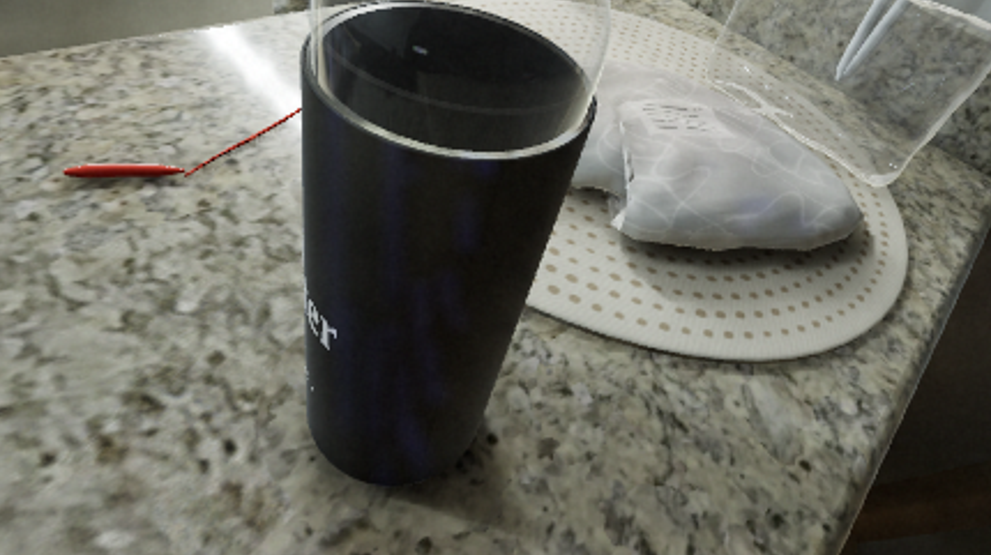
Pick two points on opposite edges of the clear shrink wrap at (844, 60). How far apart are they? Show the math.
Physical size ≈ 17.7 cm
Edges: (735, 6), (951, 114)
Size in pixels = √((951 − 735)² + (114 − 6)²) = 241 px
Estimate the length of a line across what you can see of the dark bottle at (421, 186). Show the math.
Physical size ≈ 6.2 cm
Edges: (302, 161), (557, 215)
Size in pixels = √((557 − 302)² + (215 − 161)²) = 261 px
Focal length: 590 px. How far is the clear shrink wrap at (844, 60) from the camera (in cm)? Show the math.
Distance from the camera = focal length × physical size ÷ size in pixels = 590 × 17.7 ÷ 241 = 43.3 cm
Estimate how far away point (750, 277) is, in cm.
35.7
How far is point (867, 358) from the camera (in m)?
0.336
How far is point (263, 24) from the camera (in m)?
0.444
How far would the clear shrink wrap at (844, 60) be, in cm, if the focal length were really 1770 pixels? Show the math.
Distance from the camera = focal length × physical size ÷ size in pixels = 1770 × 17.7 ÷ 241 = 130.0 cm
